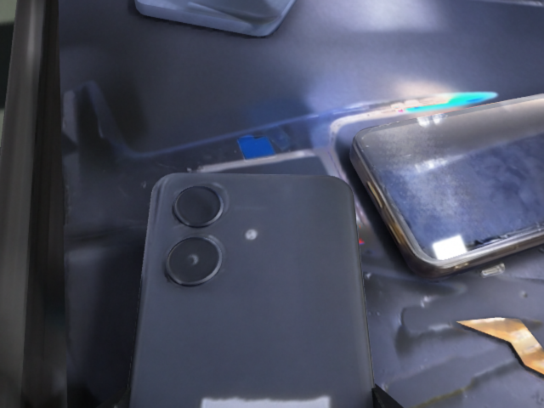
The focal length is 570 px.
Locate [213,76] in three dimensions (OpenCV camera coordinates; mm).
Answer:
(-31, -69, 307)

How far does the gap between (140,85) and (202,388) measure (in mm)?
180

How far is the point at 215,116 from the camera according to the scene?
11.45 inches

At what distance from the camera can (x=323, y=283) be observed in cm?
19.9

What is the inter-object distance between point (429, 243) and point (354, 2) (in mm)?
178

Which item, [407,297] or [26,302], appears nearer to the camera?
[407,297]

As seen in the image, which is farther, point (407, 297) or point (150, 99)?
point (150, 99)

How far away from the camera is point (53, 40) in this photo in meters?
0.398

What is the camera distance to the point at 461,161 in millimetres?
259

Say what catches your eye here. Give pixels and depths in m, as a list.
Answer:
- dark phone [456, 225]: 0.239 m
- orange flex cable [529, 354]: 0.219 m

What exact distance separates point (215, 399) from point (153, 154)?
0.450 feet

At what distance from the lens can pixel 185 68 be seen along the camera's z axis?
31.0cm

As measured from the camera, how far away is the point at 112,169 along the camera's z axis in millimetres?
271

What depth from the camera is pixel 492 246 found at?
234 millimetres

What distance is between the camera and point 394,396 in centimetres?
21.1

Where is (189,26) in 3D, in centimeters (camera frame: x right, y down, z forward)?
(-4.8, -10.3, 33.0)

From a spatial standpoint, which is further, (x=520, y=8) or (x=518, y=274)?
(x=520, y=8)

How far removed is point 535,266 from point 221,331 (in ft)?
0.463
